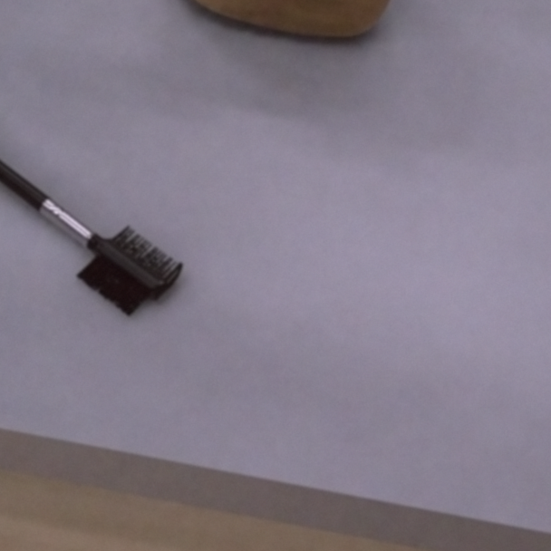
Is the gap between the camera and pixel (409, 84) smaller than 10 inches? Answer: no
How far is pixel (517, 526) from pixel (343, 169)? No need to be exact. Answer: 6 inches
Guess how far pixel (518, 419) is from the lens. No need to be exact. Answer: 18 inches
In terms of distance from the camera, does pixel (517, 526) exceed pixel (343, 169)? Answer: no
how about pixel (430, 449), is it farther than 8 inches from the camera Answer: yes
